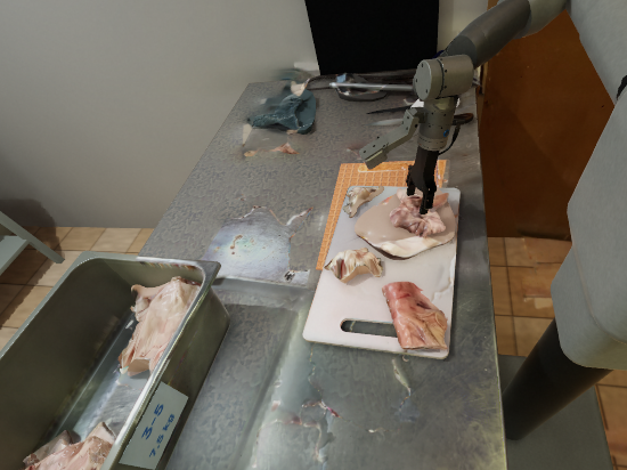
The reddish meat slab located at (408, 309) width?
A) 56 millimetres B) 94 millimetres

B

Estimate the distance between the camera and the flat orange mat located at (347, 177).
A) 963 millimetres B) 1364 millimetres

A

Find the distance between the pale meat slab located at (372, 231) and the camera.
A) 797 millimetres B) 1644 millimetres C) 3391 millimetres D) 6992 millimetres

A

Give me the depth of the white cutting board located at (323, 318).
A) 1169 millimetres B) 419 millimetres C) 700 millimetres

C

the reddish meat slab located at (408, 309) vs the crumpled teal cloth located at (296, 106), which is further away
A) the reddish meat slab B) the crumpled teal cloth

B

